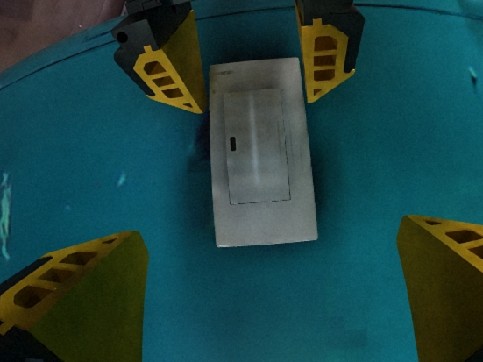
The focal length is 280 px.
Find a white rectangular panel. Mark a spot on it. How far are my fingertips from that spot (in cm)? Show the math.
Where the fingertips would meet: pixel (271, 235), depth ≈ 9.7 cm
White rectangular panel: pixel (270, 93), depth ≈ 16.3 cm
Forward = object depth - fingertip depth = 16.3 - 9.7 = 6.6 cm
Right of the fingertips ≈ -0.3 cm
Down from the fingertips ≈ -7.0 cm
Straight-line distance = √(forward² + right² + down²) = √(6.6² + (-0.3)² + (-7.0)²) = 9.6 cm
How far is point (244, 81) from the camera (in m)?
0.170
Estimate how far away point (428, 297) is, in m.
0.073
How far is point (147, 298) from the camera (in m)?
0.183
